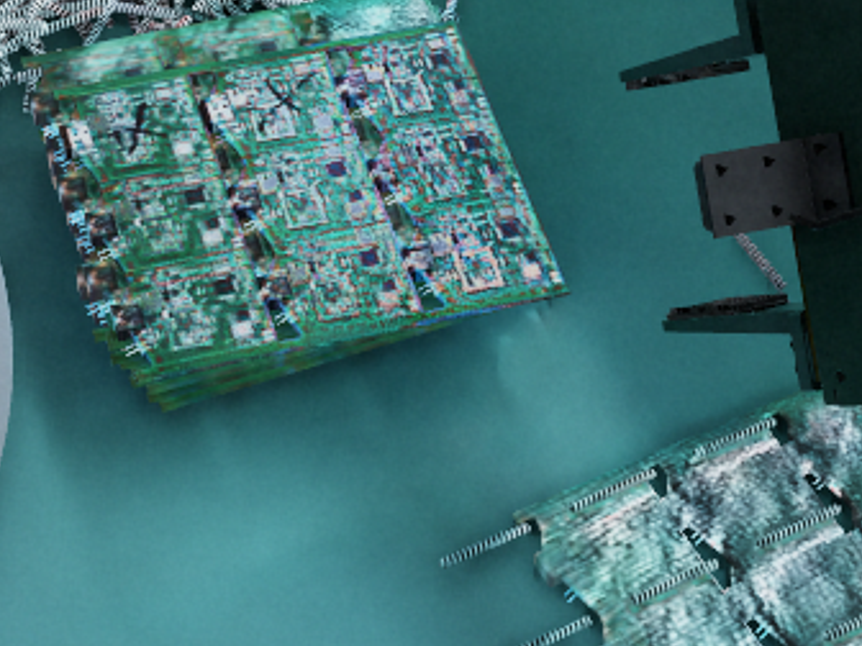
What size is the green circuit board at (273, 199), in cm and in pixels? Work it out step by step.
Real size ≈ 18.2 cm
Edges: (89, 238), (510, 151)
Size in pixels = √((510 - 89)² + (238 - 151)²) = 430 px
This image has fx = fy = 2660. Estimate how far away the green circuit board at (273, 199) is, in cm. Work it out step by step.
Distance from the camera = focal length · real size / size in pixels = 2660 · 18.2 / 430 = 112.6 cm
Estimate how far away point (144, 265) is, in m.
1.082
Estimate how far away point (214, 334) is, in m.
1.063
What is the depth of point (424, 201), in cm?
111.7
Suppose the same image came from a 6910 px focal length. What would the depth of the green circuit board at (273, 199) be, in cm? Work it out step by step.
Distance from the camera = focal length · real size / size in pixels = 6910 · 18.2 / 430 = 292.5 cm
